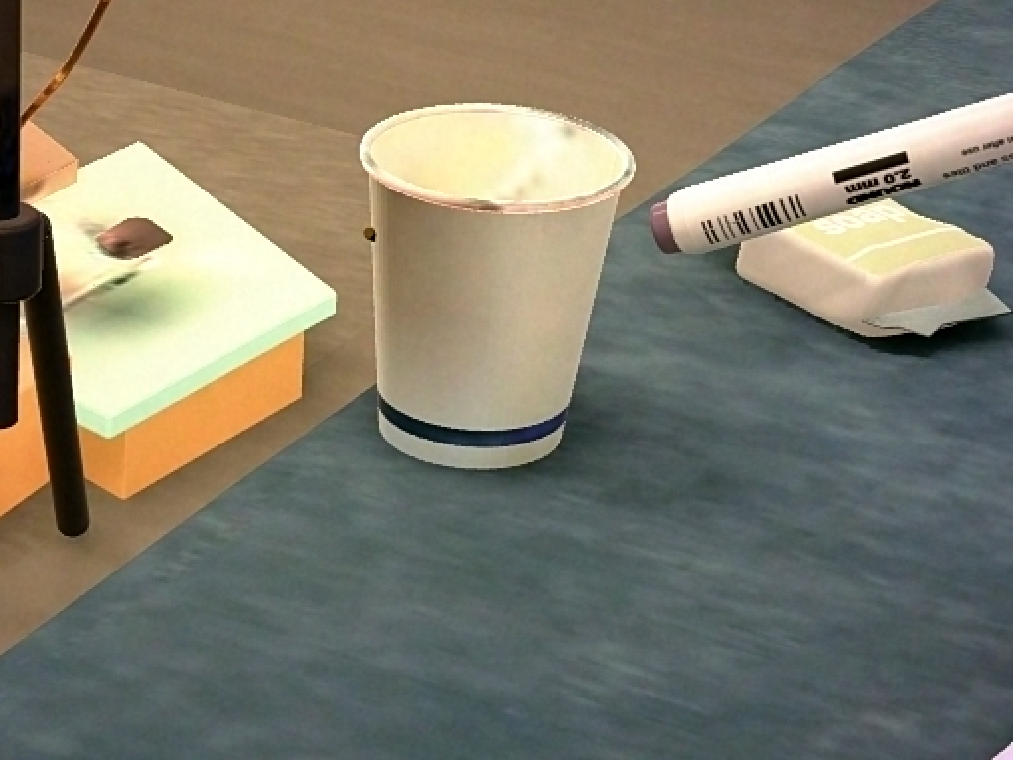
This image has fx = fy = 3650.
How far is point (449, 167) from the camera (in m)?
1.04
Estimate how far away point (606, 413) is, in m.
1.05
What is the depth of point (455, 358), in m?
1.00
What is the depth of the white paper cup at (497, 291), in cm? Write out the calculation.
Real size ≈ 10.6 cm
Edges: (497, 105), (497, 468)
Size in the image = 468 - 105 = 363 px
Depth = focal length × real size / size in the image = 3650 × 10.6 / 363 = 106.6 cm
